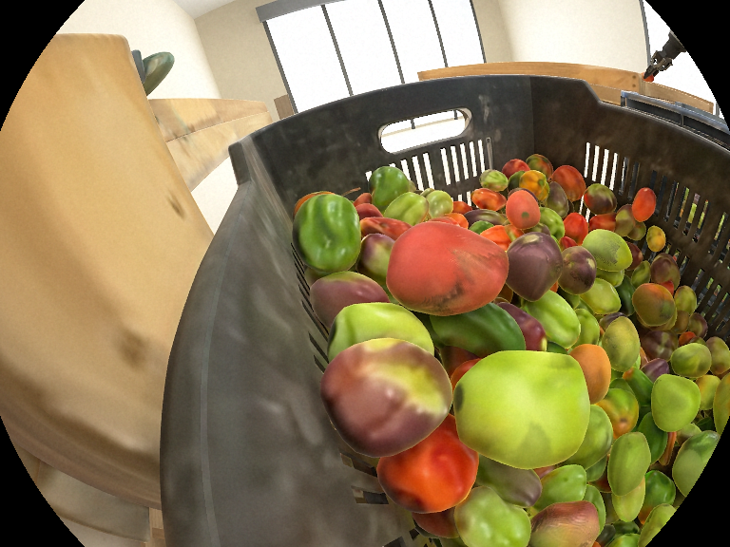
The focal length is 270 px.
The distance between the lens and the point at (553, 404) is 0.067 meters.
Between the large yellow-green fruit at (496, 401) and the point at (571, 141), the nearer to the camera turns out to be the large yellow-green fruit at (496, 401).
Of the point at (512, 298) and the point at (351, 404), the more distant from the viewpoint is the point at (512, 298).
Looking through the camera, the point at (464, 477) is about 0.080 meters away.
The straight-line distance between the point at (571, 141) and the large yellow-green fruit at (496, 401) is 0.355 meters.
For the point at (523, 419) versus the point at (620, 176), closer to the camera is the point at (523, 419).
